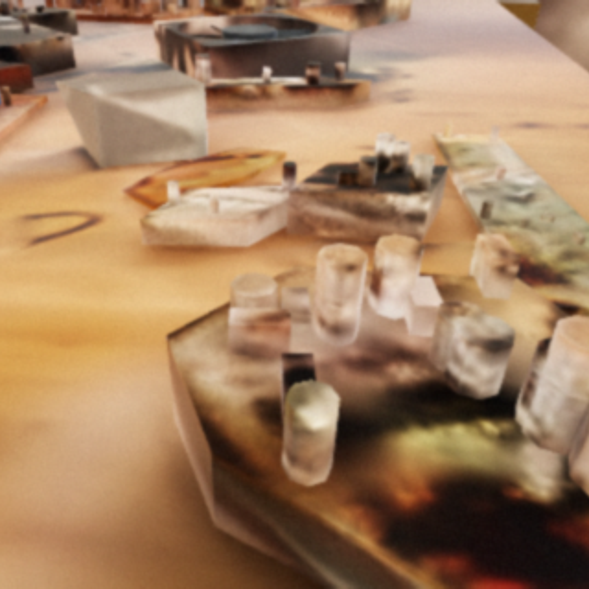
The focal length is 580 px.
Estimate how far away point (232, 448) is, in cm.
10.0
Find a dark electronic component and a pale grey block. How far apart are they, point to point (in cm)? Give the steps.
Dark electronic component: pixel (411, 194), depth ≈ 19.7 cm
Pale grey block: pixel (140, 129), depth ≈ 26.5 cm
Gap across the image ≈ 11.1 cm
Depth gap = 26.5 - 19.7 = 6.8 cm
Straight-line distance = √(gap across the image² + depth gap²) = √(11.1² + 6.8²) = 13.0 cm
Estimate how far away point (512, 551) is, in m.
0.09
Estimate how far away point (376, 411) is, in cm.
10.8
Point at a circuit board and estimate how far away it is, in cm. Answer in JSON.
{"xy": [448, 470], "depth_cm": 9.9}
